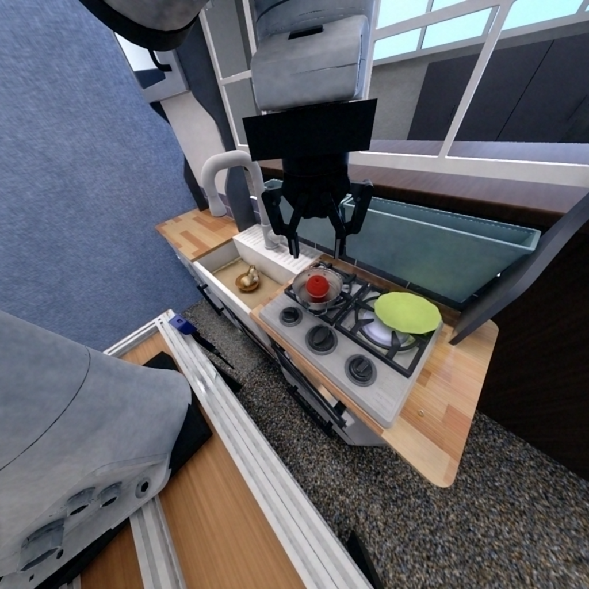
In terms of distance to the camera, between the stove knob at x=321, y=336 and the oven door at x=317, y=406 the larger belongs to the oven door.
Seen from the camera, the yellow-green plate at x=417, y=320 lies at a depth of 0.292 m.
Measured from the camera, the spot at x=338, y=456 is 0.605 m away.
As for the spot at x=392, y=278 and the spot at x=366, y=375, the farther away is the spot at x=392, y=278.
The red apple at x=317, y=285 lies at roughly 0.323 m from the camera.
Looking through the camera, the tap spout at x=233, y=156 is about 0.360 m away.
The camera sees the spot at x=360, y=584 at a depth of 0.155 m.
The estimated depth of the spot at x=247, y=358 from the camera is 0.872 m.
